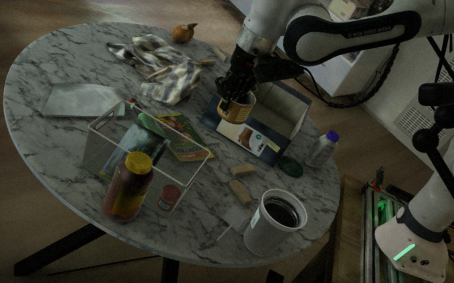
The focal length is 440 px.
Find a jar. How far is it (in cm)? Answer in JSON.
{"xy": [125, 191], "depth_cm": 90.6}
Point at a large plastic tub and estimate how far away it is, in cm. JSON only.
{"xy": [269, 232], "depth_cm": 99.9}
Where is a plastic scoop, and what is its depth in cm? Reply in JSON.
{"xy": [240, 220], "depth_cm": 106.7}
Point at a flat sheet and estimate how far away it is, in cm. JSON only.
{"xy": [77, 96], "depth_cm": 120.2}
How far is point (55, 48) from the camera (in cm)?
134.5
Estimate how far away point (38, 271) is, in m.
1.592
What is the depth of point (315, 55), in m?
0.863
